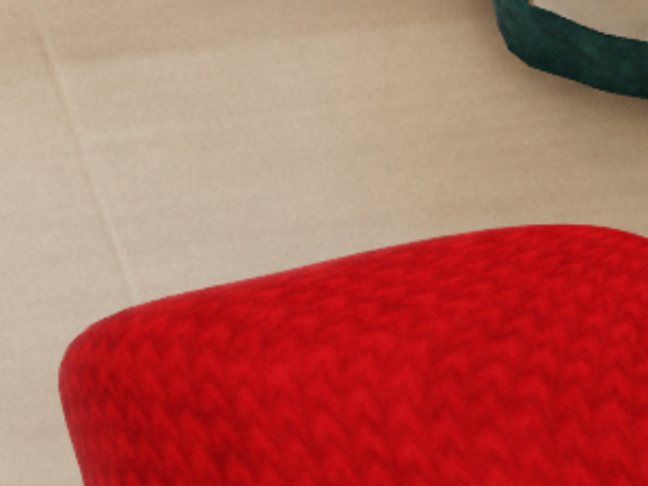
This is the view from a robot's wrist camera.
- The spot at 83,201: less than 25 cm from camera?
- Yes.
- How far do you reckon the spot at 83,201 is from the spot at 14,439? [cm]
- 3.3 cm.
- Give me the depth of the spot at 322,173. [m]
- 0.199 m.
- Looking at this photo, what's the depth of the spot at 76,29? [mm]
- 211 mm.
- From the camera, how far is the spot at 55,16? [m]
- 0.212 m.
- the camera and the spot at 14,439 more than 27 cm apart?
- No.
